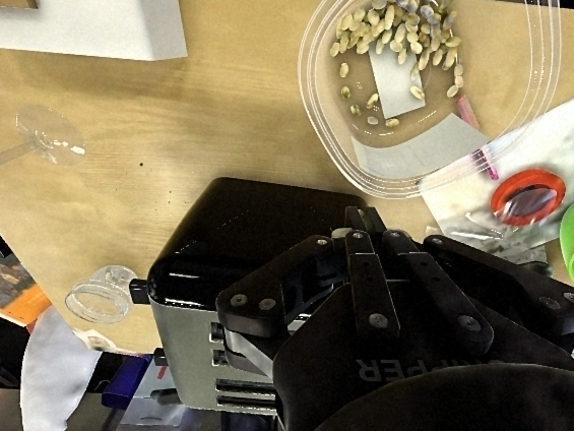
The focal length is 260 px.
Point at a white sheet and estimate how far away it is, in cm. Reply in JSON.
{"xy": [50, 349], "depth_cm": 68.0}
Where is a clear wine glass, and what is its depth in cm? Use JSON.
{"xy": [66, 143], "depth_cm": 33.2}
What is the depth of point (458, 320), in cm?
7.3
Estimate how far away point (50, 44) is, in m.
0.230
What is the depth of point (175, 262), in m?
0.224
